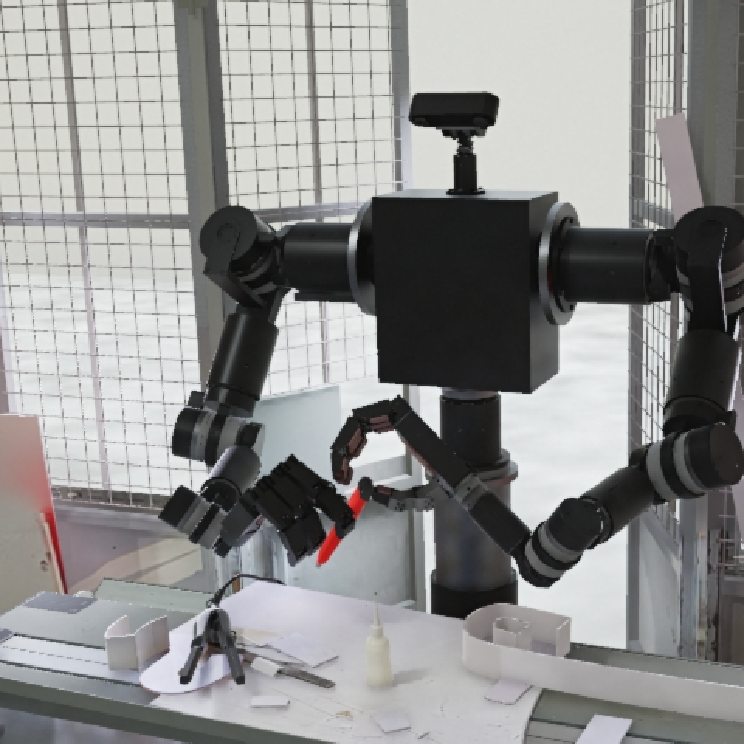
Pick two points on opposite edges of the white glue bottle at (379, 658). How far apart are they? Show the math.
Actual span ≈ 7.0 cm
Edges: (379, 637), (379, 686)
Span in pixels = 686 − 637 = 49 px
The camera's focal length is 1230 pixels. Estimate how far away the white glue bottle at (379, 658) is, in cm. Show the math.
Depth = focal length × actual span ÷ span in pixels = 1230 × 7.0 ÷ 49 = 175.7 cm
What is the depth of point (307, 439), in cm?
297.9
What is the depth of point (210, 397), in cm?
234.3
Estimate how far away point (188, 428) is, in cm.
231.2
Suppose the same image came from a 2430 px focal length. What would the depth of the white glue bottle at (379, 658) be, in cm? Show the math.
Depth = focal length × actual span ÷ span in pixels = 2430 × 7.0 ÷ 49 = 347.1 cm
